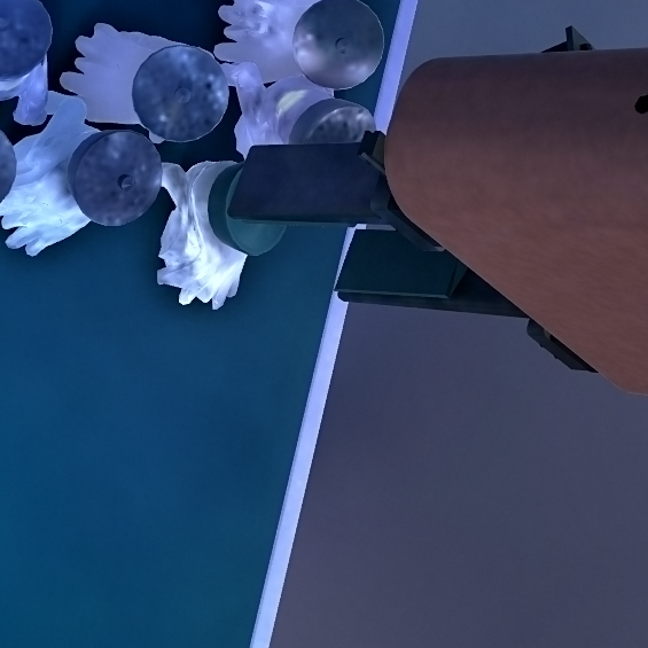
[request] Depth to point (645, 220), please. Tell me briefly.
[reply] The range from the camera to point (645, 220) is 61.1 centimeters.
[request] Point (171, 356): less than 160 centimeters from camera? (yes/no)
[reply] yes
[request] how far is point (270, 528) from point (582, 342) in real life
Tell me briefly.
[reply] Point (582, 342) and point (270, 528) sit about 14.7 centimeters from each other.
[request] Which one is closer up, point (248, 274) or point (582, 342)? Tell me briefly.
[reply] Comparing point (248, 274) and point (582, 342), the smaller distance from the camera belongs to point (582, 342).
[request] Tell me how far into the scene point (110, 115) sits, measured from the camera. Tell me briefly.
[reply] The range from the camera to point (110, 115) is 78.7 centimeters.
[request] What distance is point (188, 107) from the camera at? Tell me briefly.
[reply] Measured from the camera, point (188, 107) is 76.8 centimeters away.
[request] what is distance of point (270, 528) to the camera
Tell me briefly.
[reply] The camera is separated from point (270, 528) by 81.3 centimeters.
